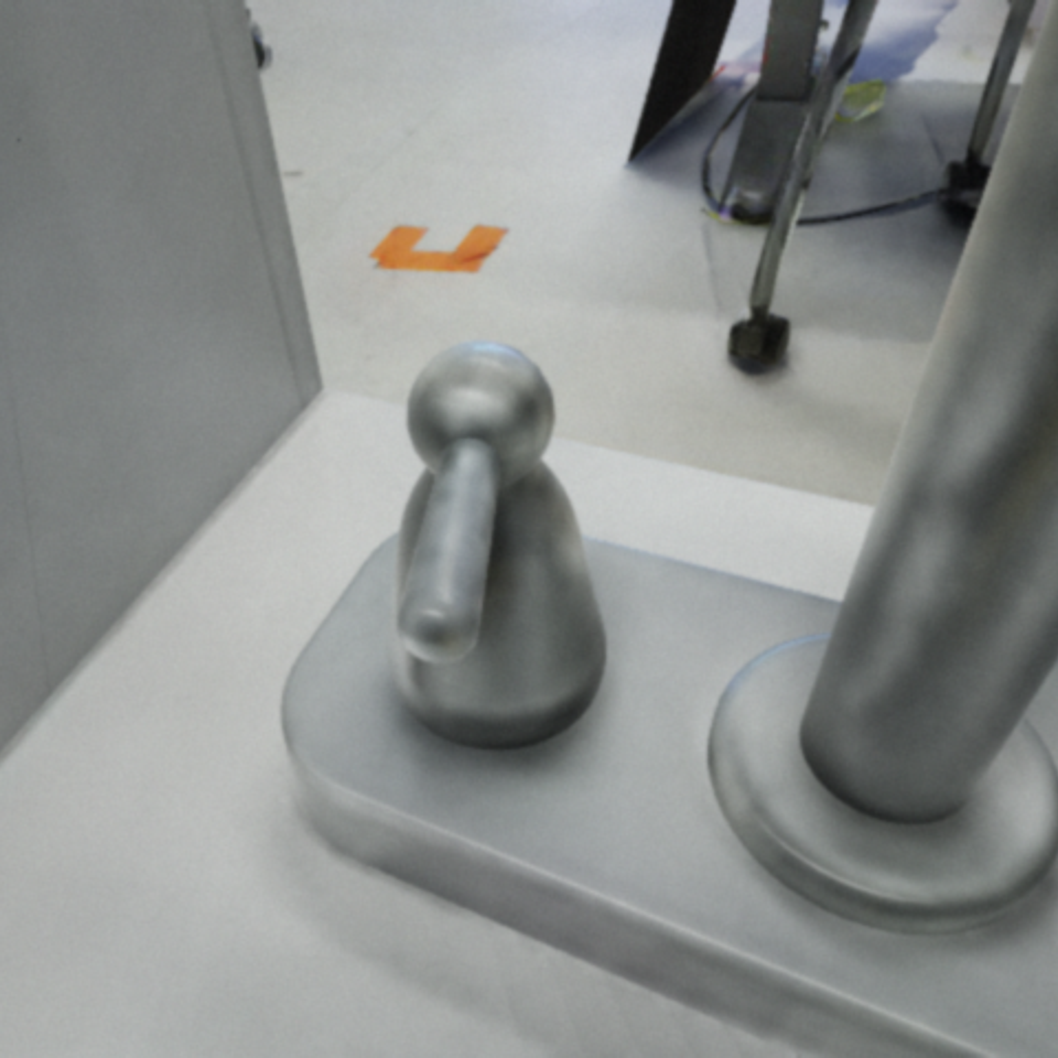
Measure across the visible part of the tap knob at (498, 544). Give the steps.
Real size: about 2.3 cm
Opposite edges: (397, 544), (583, 544)
Apparent size = 583 - 397 = 186 px
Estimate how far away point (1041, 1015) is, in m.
0.09
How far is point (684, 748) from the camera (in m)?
0.12
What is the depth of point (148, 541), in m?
0.17
